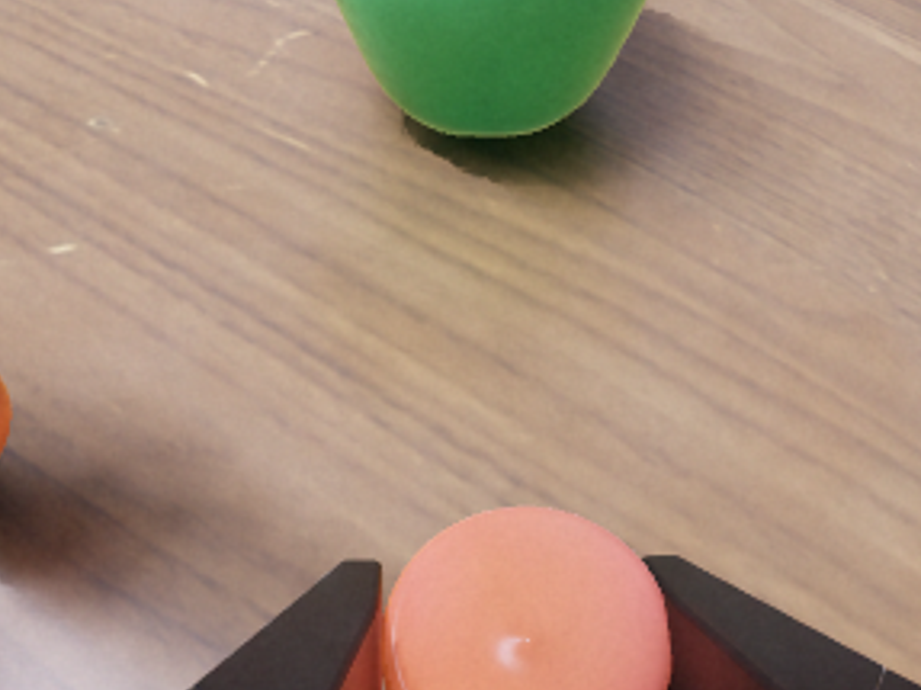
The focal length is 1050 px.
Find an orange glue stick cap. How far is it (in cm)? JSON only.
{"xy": [508, 649], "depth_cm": 9.1}
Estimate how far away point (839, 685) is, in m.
0.070
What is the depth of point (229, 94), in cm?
22.6
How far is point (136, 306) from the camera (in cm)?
19.6
